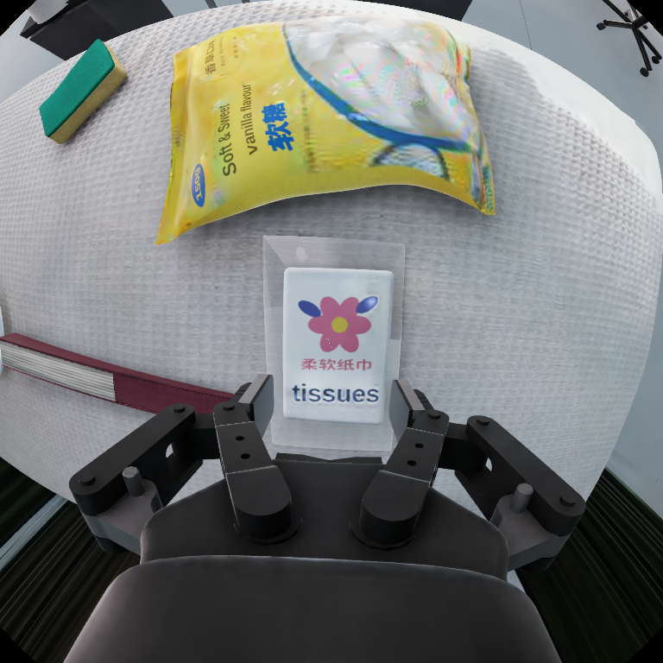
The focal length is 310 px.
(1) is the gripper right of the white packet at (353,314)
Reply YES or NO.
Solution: NO
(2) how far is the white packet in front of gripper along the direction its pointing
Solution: about 49mm
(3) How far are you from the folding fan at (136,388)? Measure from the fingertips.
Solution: about 179mm
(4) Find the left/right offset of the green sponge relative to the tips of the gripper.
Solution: left by 205mm
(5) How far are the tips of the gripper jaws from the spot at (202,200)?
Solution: about 136mm
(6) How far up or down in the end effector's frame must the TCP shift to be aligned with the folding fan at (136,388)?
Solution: down by 30mm
